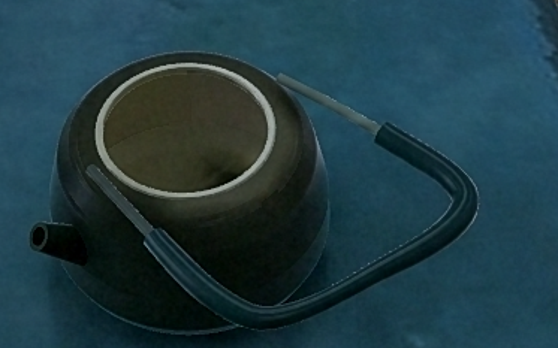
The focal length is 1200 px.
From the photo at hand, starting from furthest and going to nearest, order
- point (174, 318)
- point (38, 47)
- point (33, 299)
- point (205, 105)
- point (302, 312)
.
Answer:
point (38, 47) > point (205, 105) > point (33, 299) > point (174, 318) > point (302, 312)

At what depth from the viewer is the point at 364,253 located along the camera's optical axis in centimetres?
41.0

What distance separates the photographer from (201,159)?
431 mm

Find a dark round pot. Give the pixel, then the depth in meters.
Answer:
[234, 230], 0.354 meters

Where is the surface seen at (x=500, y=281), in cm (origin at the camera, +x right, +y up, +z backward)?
(7.3, -3.6, -40.4)

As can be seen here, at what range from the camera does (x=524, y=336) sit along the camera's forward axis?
1.282 ft

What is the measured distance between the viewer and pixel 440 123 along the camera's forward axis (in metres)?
0.448

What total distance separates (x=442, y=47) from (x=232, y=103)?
97mm

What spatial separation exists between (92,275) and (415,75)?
6.27 inches

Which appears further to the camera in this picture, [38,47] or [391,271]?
[38,47]

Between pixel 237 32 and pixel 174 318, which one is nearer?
pixel 174 318

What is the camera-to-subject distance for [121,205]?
1.140 ft

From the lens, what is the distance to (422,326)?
392mm

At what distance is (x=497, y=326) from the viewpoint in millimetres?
393

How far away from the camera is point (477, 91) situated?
45.8cm

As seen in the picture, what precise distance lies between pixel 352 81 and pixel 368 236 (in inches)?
2.88

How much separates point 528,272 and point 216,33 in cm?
15.6

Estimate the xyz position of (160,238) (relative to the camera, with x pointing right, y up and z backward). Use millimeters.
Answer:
(-33, -18, -338)
